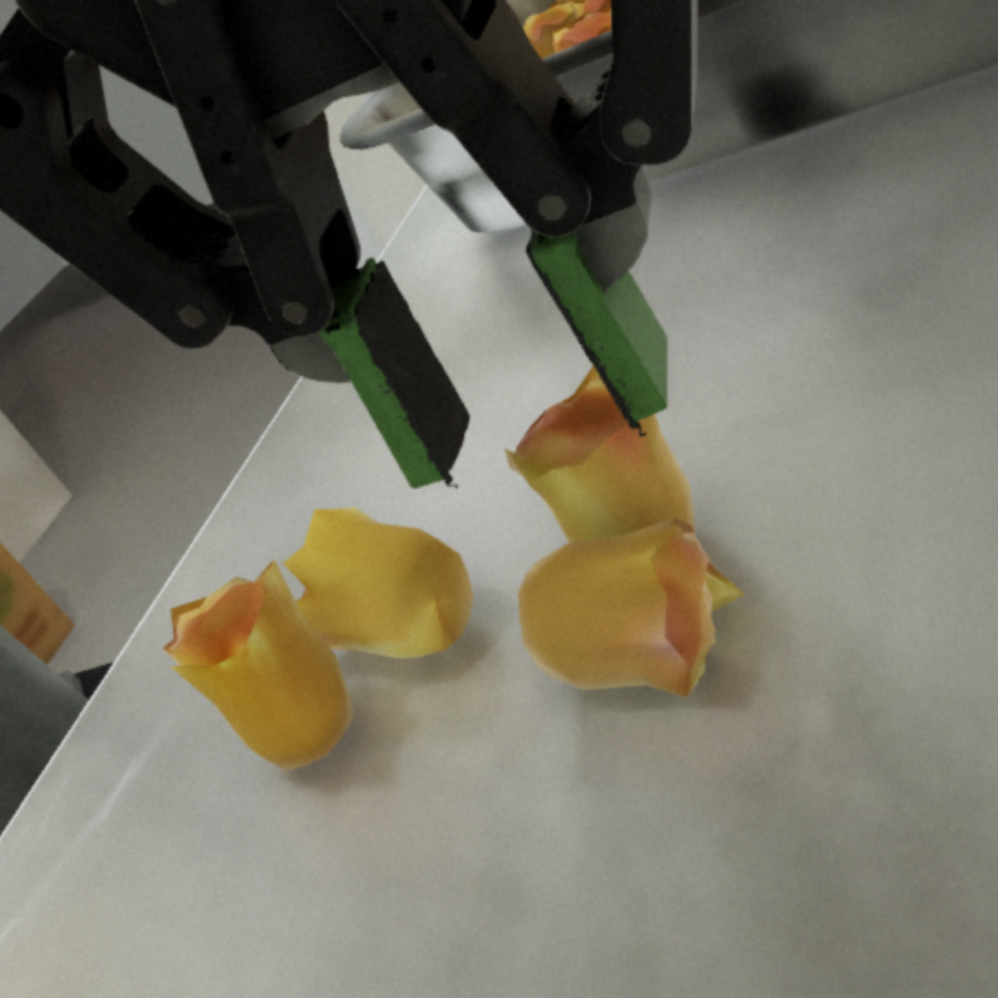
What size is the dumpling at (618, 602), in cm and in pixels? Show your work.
Real span ≈ 3.7 cm
Edge pixels: (518, 596), (716, 609)
Apparent span = √((716 − 518)² + (609 − 596)²) = 198 px
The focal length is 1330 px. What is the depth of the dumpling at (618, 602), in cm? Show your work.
Distance from the camera = focal length × real span / apparent span = 1330 × 3.7 / 198 = 24.9 cm
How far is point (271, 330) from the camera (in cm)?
24.3
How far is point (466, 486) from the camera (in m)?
0.341
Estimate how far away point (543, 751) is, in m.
0.248
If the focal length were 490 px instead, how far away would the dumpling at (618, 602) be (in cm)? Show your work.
Distance from the camera = focal length × real span / apparent span = 490 × 3.7 / 198 = 9.2 cm
